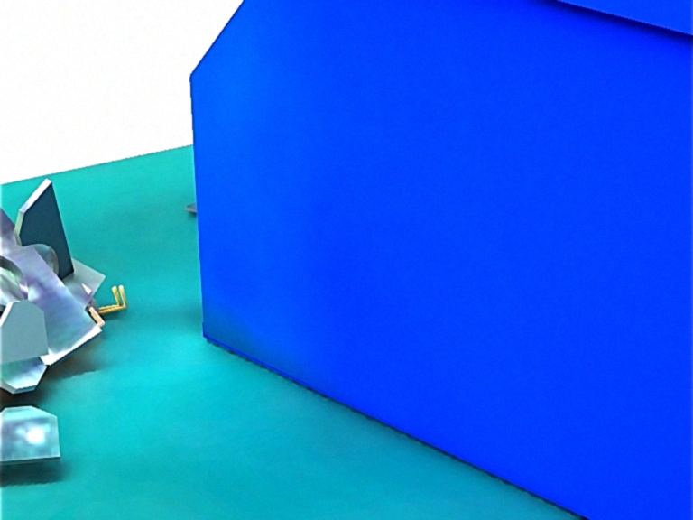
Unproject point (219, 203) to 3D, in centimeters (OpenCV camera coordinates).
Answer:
(-2.3, -1.0, 47.6)

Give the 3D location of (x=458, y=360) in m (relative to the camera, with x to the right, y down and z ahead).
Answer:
(0.019, 0.017, 0.429)

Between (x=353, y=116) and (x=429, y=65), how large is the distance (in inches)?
0.97

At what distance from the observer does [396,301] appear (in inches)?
17.29

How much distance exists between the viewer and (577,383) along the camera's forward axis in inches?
15.97

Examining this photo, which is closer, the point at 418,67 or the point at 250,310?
the point at 418,67

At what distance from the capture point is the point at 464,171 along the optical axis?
41.6 cm

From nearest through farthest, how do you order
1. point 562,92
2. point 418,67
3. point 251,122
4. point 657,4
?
point 657,4, point 562,92, point 418,67, point 251,122

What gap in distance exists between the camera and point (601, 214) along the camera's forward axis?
1.285 ft

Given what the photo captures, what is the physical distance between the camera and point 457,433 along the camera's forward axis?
434 millimetres

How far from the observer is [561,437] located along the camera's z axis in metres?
0.41

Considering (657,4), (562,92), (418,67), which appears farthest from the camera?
(418,67)

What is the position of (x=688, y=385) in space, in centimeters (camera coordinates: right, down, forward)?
(5.1, 1.9, 38.5)

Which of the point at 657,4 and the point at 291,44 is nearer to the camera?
the point at 657,4

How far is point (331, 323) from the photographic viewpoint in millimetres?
456

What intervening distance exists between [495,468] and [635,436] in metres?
0.04

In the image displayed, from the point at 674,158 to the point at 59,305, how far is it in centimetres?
14.7

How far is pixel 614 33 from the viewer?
380mm

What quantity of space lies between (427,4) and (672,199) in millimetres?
59

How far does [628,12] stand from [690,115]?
1.7cm

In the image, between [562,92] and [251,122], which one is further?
[251,122]

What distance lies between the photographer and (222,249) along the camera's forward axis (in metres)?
0.48
